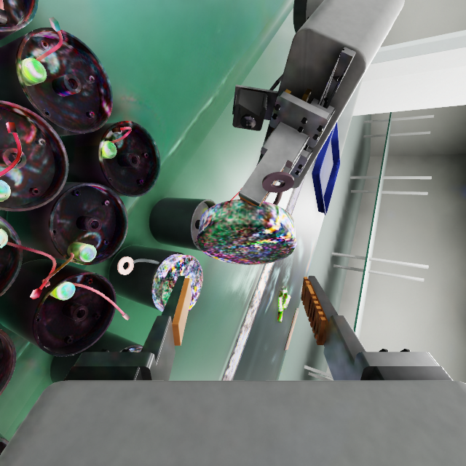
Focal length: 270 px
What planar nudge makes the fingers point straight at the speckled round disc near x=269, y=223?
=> 1.5cm to the right, 3.2cm up.
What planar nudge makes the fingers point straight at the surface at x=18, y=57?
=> 15.6cm to the left, 13.0cm up.
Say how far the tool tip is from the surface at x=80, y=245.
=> About 16.5cm.
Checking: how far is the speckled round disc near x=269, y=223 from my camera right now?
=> About 17.4cm.
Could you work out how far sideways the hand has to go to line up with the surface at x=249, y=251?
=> 0.4cm to the right.
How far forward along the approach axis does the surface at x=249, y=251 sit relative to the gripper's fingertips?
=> About 4.7cm.
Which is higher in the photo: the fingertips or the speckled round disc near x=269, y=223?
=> The speckled round disc near x=269, y=223.
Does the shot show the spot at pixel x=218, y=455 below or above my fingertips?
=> Below.
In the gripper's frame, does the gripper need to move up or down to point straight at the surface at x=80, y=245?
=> Down.
